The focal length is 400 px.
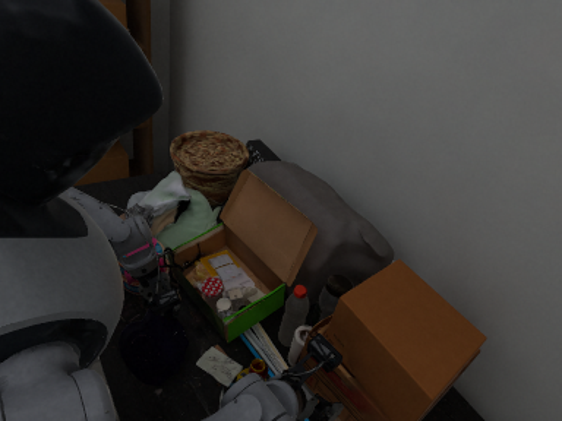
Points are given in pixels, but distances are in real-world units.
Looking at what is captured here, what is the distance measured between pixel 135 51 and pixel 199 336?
0.87m

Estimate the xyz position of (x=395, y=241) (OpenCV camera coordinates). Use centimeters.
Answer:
(36.0, 9.8, 122.9)

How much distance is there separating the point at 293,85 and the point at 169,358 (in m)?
1.02

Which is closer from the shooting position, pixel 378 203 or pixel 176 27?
pixel 378 203

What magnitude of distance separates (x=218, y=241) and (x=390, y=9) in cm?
85.5

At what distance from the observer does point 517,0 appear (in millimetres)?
799

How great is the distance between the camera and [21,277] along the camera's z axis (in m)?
0.45

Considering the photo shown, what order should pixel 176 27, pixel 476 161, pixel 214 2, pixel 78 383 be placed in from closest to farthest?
pixel 78 383 < pixel 476 161 < pixel 214 2 < pixel 176 27

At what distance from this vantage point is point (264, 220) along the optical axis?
117.7 centimetres

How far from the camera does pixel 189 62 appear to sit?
2249 millimetres

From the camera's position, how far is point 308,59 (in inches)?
54.98

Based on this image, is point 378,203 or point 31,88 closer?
point 31,88

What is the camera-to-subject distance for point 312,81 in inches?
55.19

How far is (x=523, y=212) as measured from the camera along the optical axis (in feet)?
2.88

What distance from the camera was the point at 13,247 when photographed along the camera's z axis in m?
0.46

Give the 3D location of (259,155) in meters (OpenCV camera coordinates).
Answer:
(-0.077, -0.206, 1.511)

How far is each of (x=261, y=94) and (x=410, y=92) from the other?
0.79 metres
